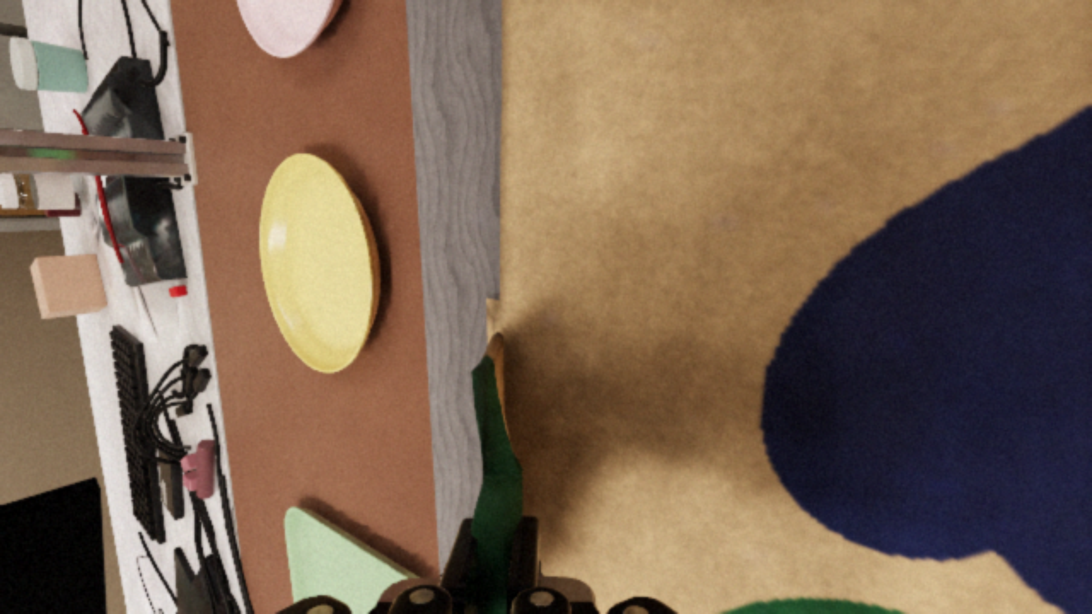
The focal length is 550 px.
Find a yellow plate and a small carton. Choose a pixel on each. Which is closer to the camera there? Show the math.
Yellow plate: pixel (311, 316), depth ≈ 52.2 cm
Small carton: pixel (63, 292), depth ≈ 99.2 cm
Depths: 52.2 < 99.2
Closer: yellow plate
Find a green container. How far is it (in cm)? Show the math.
Position in the image: (69, 74)
Opposite edges: (47, 90), (50, 44)
Apparent size = √((50 − 47)² + (90 − 44)²) = 46 px
Actual size ≈ 6.9 cm
Depth = focal length × actual size / apparent size = 550 × 6.9 / 46 = 82.5 cm
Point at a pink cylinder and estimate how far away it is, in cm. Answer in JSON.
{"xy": [203, 447], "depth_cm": 74.8}
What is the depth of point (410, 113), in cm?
39.2
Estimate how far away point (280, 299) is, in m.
0.534
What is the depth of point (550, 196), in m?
0.180
